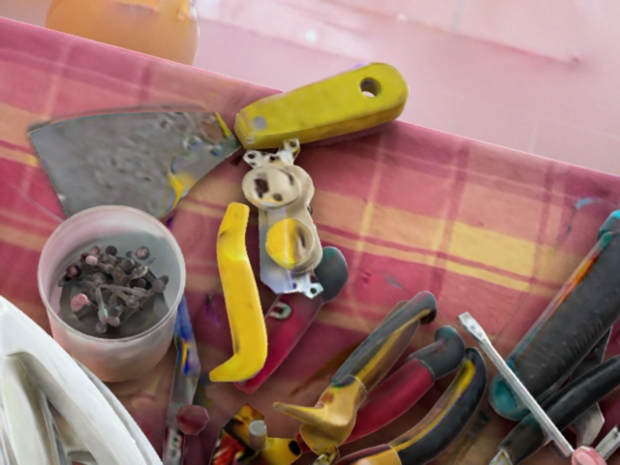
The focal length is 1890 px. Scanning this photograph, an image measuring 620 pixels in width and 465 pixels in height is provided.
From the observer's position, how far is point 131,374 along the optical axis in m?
0.911

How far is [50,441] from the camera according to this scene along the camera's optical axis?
80.6 centimetres

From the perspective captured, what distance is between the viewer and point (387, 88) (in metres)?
1.011

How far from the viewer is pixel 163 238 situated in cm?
89.7

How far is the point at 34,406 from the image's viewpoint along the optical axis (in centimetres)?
79.9

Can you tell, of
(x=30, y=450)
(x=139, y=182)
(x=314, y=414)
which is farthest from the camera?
(x=139, y=182)

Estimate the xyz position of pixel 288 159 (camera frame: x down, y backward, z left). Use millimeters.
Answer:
(-38, -984, 11)

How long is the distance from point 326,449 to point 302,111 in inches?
7.86

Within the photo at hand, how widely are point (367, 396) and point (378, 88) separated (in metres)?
0.186

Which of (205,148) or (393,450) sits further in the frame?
(205,148)

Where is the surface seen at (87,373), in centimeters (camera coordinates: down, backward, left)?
(6.4, -86.5, 10.2)

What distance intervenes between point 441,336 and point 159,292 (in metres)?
0.145

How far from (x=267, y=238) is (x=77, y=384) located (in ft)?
0.526

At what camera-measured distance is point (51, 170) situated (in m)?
0.973

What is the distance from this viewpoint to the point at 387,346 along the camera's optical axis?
91.4 centimetres

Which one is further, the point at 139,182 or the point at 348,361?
the point at 139,182

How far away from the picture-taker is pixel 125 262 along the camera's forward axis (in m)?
0.896
